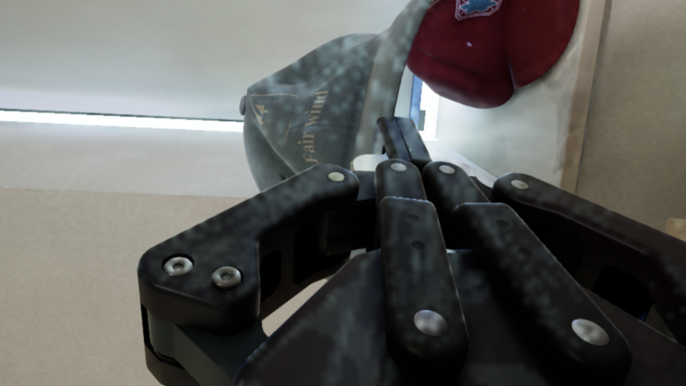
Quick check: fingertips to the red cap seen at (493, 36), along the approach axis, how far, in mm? Approximately 401 millimeters.
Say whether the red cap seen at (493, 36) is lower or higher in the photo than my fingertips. The red cap seen at (493, 36) is higher in the photo.
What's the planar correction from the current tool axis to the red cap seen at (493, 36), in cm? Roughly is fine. It's 19 centimeters to the right and 5 centimeters down in the gripper's frame.
